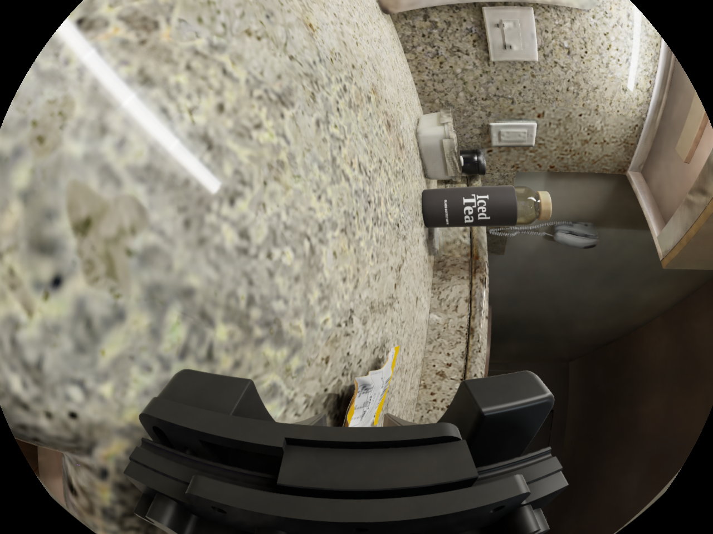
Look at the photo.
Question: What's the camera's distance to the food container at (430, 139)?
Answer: Relative to the camera, the food container at (430, 139) sits at a depth of 16.1 inches.

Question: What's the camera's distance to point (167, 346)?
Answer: Relative to the camera, point (167, 346) sits at a depth of 2.6 inches.

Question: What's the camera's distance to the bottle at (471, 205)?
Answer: Relative to the camera, the bottle at (471, 205) sits at a depth of 15.4 inches.

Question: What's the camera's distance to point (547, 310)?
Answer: Relative to the camera, point (547, 310) sits at a depth of 55.4 inches.

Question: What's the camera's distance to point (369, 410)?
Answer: Relative to the camera, point (369, 410) sits at a depth of 6.6 inches.

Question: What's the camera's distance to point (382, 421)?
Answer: Relative to the camera, point (382, 421) sits at a depth of 10.0 inches.

